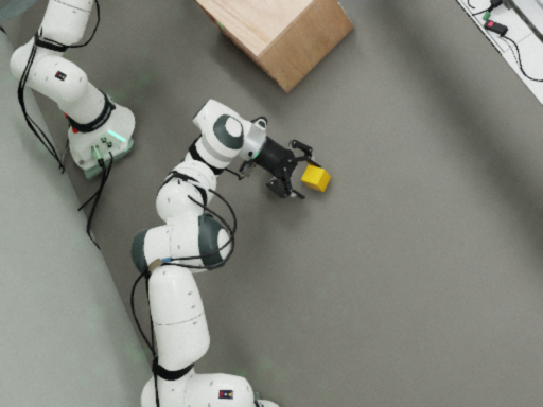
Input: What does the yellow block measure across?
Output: 0.2 feet
